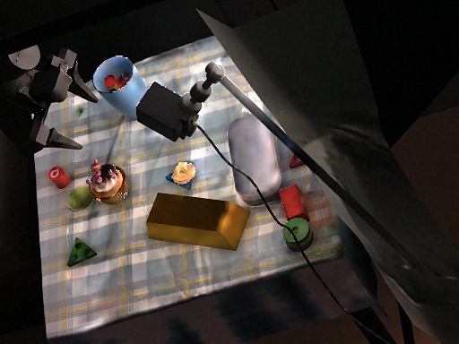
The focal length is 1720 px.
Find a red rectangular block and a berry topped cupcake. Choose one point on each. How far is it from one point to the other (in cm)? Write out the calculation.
Red rectangular block: at (297, 200), depth ≈ 273.2 cm
Berry topped cupcake: at (103, 184), depth ≈ 287.1 cm
Gap in the image plane ≈ 31.8 cm
Depth gap = 287.1 - 273.2 = 13.9 cm
Straight-line distance = √(gap in the image plane² + depth gap²) = √(31.8² + 13.9²) = 34.7 cm
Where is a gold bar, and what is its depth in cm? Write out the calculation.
Pixel: (223, 215)
Opposite edges: (149, 214), (244, 227)
Apparent size = √((244 - 149)² + (227 - 214)²) = 96 px
Actual size ≈ 16.0 cm
Depth = focal length × actual size / apparent size = 1720 × 16.0 / 96 = 286.7 cm
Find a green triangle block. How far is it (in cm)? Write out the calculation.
Pixel: (75, 252)
Opposite edges: (70, 266), (87, 245)
Apparent size = √((87 - 70)² + (266 - 245)²) = 27 px
Actual size ≈ 4.5 cm
Depth = focal length × actual size / apparent size = 1720 × 4.5 / 27 = 286.7 cm
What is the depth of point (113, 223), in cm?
288.7
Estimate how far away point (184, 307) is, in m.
2.771
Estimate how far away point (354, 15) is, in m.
2.796
